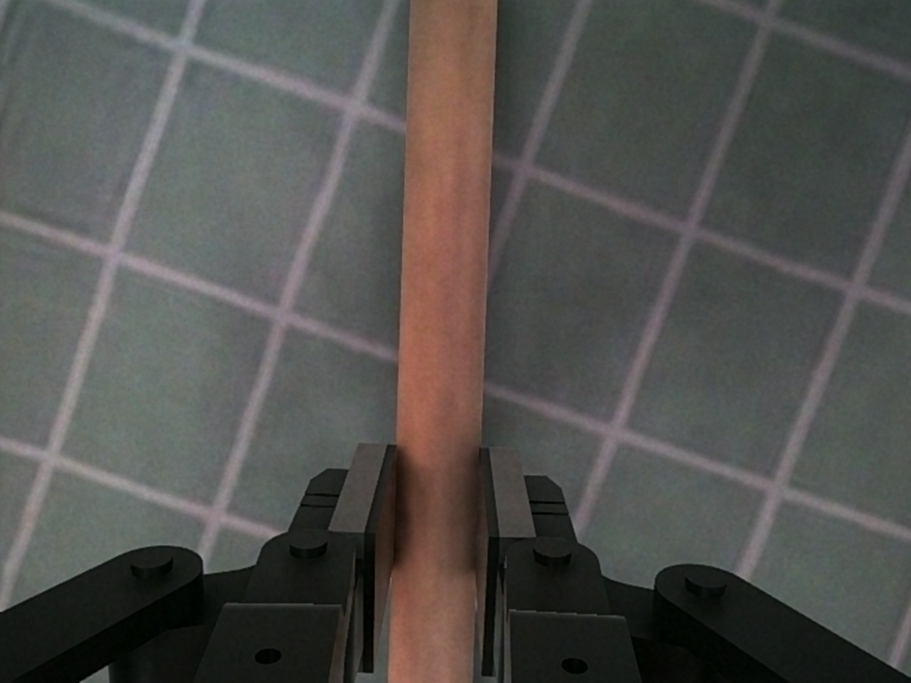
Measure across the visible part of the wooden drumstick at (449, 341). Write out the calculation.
Physical span ≈ 1.5 cm
Opposite edges: (400, 340), (485, 342)
Apparent span = √((485 − 400)² + (342 − 340)²) = 85 px
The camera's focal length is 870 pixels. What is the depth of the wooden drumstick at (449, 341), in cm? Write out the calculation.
Depth = focal length × physical span ÷ apparent span = 870 × 1.5 ÷ 85 = 15.4 cm
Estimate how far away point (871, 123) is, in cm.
18.5
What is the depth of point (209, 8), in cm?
18.2
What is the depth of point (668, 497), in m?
0.191
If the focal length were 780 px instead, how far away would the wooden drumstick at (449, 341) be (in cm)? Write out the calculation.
Depth = focal length × physical span ÷ apparent span = 780 × 1.5 ÷ 85 = 13.8 cm
